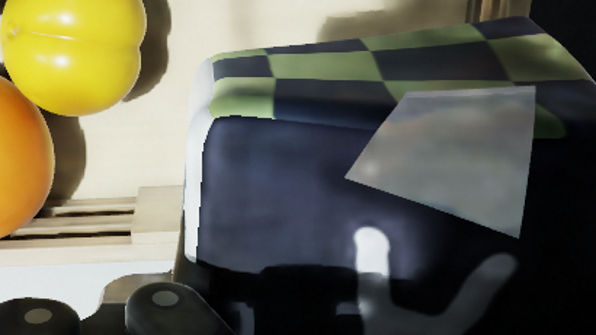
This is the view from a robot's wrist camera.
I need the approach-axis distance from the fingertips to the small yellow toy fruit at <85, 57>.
141 mm
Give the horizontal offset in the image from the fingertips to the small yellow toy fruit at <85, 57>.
Left 85 mm
